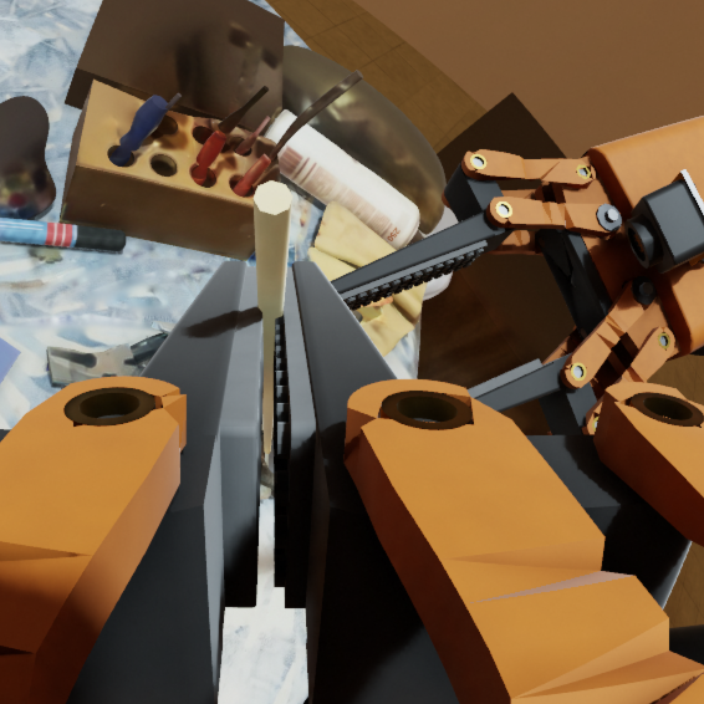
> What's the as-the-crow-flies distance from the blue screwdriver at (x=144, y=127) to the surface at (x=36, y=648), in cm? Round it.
About 47 cm.
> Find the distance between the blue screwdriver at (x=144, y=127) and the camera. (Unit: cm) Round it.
About 43 cm.
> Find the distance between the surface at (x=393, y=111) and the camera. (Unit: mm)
About 758 mm.
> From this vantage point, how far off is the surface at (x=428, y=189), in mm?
About 730 mm.
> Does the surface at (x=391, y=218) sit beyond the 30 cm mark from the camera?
Yes.
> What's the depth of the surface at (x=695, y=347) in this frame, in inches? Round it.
About 8 in.
